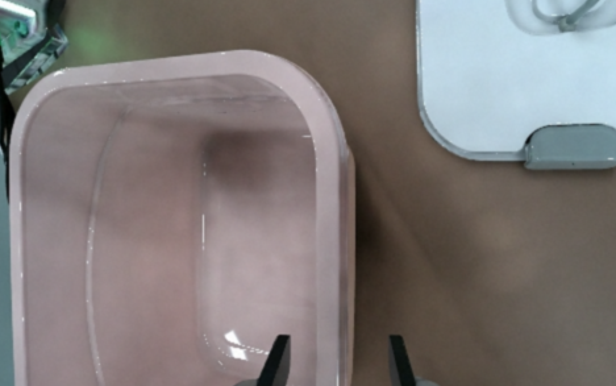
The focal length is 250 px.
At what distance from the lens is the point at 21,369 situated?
0.750 feet

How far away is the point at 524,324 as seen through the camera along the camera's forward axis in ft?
0.694

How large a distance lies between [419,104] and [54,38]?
1.644 feet

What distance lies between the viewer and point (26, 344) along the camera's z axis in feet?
0.744

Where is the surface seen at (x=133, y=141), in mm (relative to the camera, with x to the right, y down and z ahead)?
(-151, -51, 259)

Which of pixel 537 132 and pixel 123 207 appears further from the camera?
pixel 123 207

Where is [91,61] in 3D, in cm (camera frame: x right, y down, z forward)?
(-28.4, -18.7, 38.9)

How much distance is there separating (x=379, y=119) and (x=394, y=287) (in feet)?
0.563

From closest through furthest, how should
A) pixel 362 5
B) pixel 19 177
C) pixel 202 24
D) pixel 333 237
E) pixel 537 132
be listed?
pixel 333 237
pixel 537 132
pixel 19 177
pixel 362 5
pixel 202 24

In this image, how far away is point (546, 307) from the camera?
0.202 metres

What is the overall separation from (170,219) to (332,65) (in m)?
0.238

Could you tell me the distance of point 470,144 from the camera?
196 millimetres

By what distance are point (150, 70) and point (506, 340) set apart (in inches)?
13.66

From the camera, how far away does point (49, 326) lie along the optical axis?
0.775 ft

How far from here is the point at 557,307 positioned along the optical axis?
19.8cm

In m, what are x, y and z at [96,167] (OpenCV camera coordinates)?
(-0.168, -0.026, 0.246)

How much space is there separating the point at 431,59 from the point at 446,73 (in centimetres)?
1.9

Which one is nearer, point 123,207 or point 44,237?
point 44,237

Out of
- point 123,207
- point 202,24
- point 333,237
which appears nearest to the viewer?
point 333,237

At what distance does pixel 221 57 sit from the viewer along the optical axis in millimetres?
135

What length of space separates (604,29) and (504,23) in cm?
7.2

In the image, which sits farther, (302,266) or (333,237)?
(302,266)

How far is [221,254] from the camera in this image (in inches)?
13.20
